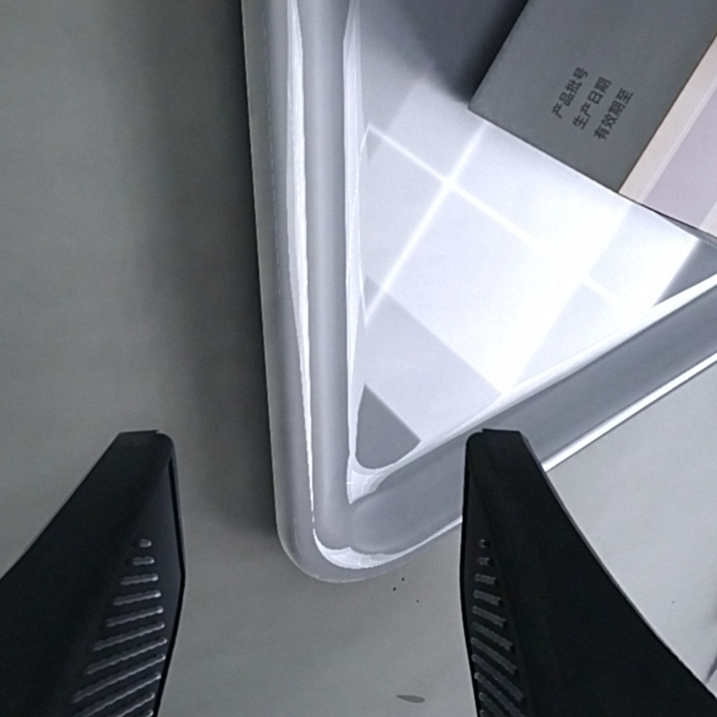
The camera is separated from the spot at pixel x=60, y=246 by 14.1 centimeters.
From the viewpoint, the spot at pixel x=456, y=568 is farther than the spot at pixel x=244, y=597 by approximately 5.4 centimeters.
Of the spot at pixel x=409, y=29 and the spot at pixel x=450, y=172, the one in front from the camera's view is the spot at pixel x=409, y=29.
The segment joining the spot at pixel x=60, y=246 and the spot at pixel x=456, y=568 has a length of 16.0 centimeters.
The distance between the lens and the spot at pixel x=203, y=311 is 16.4 centimeters.
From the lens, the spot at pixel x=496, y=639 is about 10.0 centimeters away.
